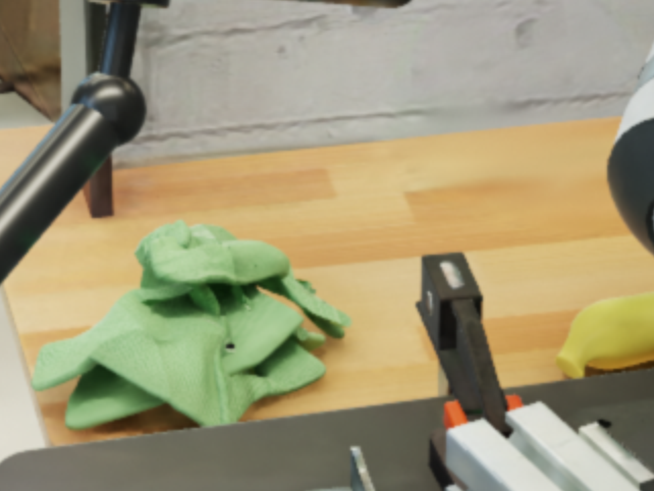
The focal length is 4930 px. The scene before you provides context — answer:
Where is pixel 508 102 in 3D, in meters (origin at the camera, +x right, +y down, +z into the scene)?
(0.086, -0.068, 2.345)

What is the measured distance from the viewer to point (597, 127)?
2351mm

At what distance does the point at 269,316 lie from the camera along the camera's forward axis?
2142mm

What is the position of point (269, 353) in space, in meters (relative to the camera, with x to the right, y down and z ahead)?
(-0.025, 0.047, 2.133)

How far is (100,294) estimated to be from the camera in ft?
7.271

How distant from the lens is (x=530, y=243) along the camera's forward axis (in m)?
2.256

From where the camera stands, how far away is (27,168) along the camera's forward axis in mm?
1495

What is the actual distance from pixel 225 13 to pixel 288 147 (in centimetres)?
7.8

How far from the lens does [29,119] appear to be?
3546 millimetres

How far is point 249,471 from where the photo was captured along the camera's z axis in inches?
70.10

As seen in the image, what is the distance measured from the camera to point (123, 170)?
2.314 metres

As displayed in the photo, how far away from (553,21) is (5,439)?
3.057 ft
